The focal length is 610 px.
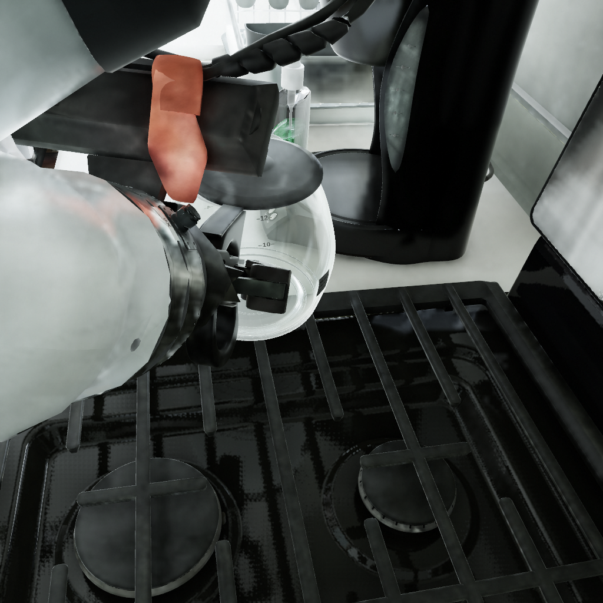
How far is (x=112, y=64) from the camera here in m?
0.181

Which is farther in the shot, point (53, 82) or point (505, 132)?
point (505, 132)

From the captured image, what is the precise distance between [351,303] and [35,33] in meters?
0.457

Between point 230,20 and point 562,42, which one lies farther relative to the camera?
point 230,20

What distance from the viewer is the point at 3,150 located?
0.688 ft

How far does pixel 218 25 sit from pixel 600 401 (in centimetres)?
148.1

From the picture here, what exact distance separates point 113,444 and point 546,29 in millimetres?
726

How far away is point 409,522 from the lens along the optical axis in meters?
0.455

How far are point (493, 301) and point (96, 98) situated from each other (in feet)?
1.477

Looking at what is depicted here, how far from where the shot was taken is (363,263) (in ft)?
2.276

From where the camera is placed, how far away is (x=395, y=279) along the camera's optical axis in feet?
2.214

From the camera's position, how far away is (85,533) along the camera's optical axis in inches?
17.09

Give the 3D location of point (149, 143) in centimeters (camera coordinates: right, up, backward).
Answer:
(-6.6, 6.9, -26.3)

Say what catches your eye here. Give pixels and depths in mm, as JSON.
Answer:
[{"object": "stove grate", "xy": [554, 387], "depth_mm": 522}]

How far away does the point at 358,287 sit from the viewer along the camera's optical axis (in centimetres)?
66.0

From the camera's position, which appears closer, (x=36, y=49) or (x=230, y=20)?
(x=36, y=49)

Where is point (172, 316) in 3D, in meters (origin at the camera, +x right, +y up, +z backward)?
(-0.050, -0.006, -0.237)

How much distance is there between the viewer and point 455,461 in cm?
53.1
